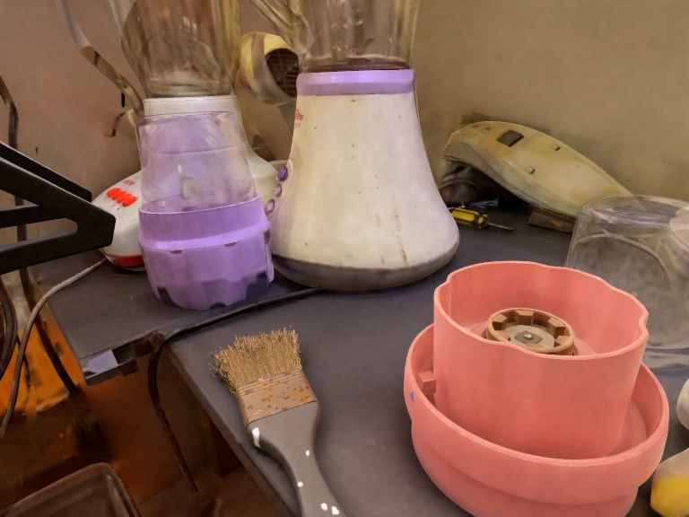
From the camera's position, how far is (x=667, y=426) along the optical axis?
15.9 cm

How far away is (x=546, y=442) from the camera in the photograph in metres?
0.158

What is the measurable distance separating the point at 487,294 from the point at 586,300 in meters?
0.046

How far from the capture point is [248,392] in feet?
0.768

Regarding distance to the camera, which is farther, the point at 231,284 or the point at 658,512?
the point at 231,284

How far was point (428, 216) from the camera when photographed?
0.377m

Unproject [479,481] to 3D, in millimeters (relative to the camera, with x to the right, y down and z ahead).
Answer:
(54, 89, 167)

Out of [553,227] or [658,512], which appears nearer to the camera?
[658,512]

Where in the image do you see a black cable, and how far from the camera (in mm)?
[152,390], 313 mm

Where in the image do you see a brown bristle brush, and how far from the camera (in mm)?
[260,383], 240 mm

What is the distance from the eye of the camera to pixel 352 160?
0.359 meters

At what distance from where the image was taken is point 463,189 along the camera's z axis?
22.42 inches

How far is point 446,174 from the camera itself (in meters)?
0.623

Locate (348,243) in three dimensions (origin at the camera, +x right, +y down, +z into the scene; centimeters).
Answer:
(0.3, -1.2, 34.3)

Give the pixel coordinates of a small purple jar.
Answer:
[221, 242]

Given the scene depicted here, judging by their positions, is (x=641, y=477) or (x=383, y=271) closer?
(x=641, y=477)

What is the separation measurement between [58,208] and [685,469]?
28.0cm

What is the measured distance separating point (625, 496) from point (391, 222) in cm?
23.9

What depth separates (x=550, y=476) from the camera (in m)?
0.147

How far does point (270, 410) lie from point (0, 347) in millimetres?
287
